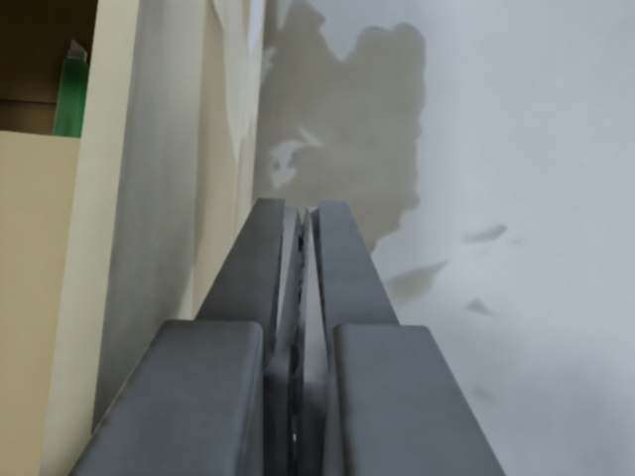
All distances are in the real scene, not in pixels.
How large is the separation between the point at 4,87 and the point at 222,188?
27.2 cm

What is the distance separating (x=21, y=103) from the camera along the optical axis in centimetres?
29.7

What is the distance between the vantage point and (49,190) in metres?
0.149

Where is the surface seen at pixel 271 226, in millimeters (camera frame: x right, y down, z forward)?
(-6, -2, 61)

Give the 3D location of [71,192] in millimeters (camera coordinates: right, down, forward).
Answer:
(-81, -15, 150)

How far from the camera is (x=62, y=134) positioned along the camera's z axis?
0.930 feet

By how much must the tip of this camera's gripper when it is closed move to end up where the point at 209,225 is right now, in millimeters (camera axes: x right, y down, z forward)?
(-19, -4, 17)

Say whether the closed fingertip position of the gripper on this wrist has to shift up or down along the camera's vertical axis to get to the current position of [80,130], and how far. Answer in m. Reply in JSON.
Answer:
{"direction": "up", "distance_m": 0.069}

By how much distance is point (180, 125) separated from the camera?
0.181ft

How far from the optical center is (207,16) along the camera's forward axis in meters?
0.071

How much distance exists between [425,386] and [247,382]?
0.011 meters

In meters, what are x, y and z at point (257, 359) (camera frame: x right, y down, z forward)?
(-0.004, 0.008, 0.030)

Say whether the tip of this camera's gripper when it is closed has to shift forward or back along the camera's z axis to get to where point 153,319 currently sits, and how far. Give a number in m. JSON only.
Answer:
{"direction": "back", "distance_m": 0.026}

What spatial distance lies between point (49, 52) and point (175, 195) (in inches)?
12.48

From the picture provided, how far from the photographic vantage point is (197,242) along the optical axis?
0.249 ft

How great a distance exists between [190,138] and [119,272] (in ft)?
0.105

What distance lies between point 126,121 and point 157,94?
0.40 inches

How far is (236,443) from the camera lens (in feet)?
0.077

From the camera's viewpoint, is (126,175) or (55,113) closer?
(126,175)

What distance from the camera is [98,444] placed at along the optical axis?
0.075 ft

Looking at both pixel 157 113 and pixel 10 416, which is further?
pixel 10 416

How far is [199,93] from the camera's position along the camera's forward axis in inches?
2.69

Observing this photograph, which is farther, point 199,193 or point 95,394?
point 199,193

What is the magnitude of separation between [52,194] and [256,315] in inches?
5.36

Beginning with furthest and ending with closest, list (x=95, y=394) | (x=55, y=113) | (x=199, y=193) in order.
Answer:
1. (x=55, y=113)
2. (x=199, y=193)
3. (x=95, y=394)

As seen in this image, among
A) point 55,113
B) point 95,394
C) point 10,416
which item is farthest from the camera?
point 55,113

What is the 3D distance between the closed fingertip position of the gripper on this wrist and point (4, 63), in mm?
322
